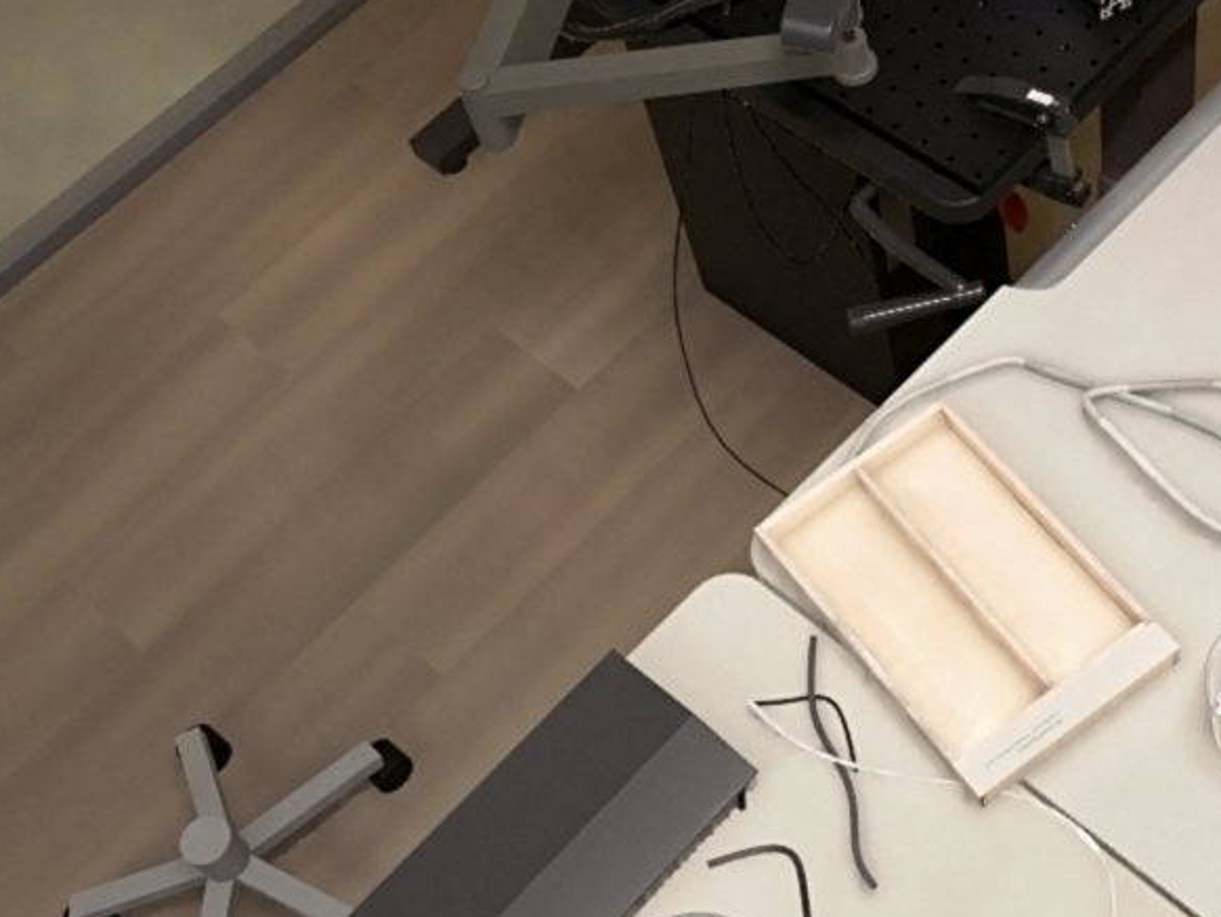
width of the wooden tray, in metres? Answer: 0.18 m
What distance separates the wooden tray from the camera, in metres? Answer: 1.45 m
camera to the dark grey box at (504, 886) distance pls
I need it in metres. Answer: 1.37 m
